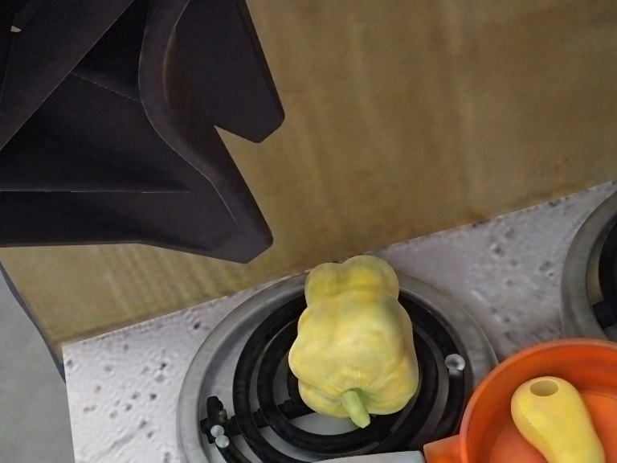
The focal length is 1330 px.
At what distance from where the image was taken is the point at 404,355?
49.3 centimetres

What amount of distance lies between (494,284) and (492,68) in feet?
0.316

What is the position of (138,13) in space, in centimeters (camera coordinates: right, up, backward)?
(-2.9, 3.7, -22.6)

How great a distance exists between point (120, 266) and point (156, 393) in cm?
5.6

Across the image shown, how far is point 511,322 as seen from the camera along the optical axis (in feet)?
1.819

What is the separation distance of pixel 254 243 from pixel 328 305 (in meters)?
0.205

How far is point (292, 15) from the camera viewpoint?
49.1cm

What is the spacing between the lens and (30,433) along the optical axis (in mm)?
1324

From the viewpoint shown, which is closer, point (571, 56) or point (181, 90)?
point (181, 90)

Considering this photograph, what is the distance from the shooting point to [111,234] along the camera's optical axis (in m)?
0.286

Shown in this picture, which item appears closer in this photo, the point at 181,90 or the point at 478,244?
the point at 181,90

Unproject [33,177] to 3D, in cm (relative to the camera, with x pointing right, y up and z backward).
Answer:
(-5.3, 1.0, -25.5)

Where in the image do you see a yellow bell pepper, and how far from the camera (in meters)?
(338, 353), 0.483 meters

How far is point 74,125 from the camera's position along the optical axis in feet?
0.841

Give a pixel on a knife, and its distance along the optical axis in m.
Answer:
[559,436], 0.478 m

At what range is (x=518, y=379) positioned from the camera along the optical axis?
1.652 feet

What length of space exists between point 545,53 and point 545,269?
96 millimetres

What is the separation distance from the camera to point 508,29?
0.516 metres

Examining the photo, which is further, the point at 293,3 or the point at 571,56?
the point at 571,56
